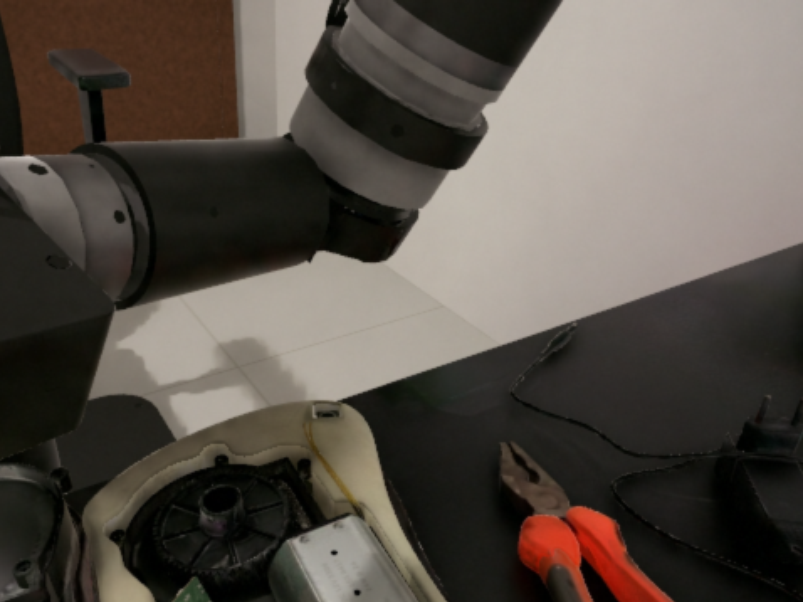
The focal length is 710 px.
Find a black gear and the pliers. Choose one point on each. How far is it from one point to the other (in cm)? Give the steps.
Black gear: pixel (205, 515), depth ≈ 32.9 cm
Pliers: pixel (556, 565), depth ≈ 35.5 cm
Difference across the image ≈ 17.4 cm
Depth difference = 35.5 - 32.9 = 2.6 cm
Distance = sqrt(difference across the image^2 + depth difference^2) = sqrt(17.4^2 + 2.6^2) = 17.6 cm
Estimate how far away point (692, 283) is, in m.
0.689
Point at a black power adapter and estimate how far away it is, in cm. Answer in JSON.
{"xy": [771, 503], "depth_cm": 38.6}
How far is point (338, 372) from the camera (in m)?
1.970
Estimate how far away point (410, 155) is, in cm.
26.3
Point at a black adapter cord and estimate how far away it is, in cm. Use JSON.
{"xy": [572, 330], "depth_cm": 58.2}
